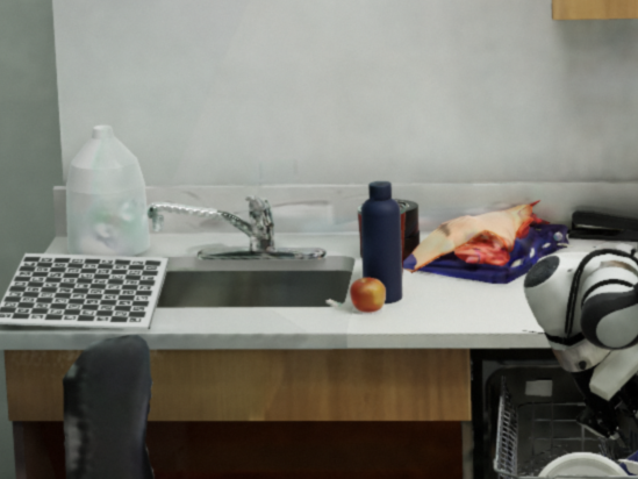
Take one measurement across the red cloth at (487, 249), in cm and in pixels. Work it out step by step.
True span: about 9.0 cm
Edge pixels: (460, 247), (506, 252)
Apparent span = sqrt((506 - 460)^2 + (252 - 247)^2) = 46 px
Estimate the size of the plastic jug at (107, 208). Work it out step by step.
True span: about 25.5 cm
Edge pixels: (104, 125), (109, 255)
Apparent span = sqrt((109 - 104)^2 + (255 - 125)^2) = 130 px
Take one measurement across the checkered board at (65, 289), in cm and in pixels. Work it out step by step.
True span: about 28.5 cm
Edge pixels: (8, 288), (160, 293)
Apparent span = sqrt((160 - 8)^2 + (293 - 288)^2) = 152 px
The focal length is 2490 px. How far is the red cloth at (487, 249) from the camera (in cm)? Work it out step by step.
Distance from the camera = focal length * true span / apparent span = 2490 * 9.0 / 46 = 487.2 cm
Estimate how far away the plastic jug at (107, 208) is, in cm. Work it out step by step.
Distance from the camera = focal length * true span / apparent span = 2490 * 25.5 / 130 = 488.4 cm
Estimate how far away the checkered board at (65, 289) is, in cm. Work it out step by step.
Distance from the camera = focal length * true span / apparent span = 2490 * 28.5 / 152 = 466.9 cm
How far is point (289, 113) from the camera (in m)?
4.944
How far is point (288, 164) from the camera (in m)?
4.972
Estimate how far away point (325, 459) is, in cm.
471.3
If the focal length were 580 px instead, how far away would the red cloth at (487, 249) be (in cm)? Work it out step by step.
Distance from the camera = focal length * true span / apparent span = 580 * 9.0 / 46 = 113.5 cm
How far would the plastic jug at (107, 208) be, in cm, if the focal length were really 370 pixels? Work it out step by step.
Distance from the camera = focal length * true span / apparent span = 370 * 25.5 / 130 = 72.6 cm
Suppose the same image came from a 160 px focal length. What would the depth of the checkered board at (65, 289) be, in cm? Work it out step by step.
Distance from the camera = focal length * true span / apparent span = 160 * 28.5 / 152 = 30.0 cm
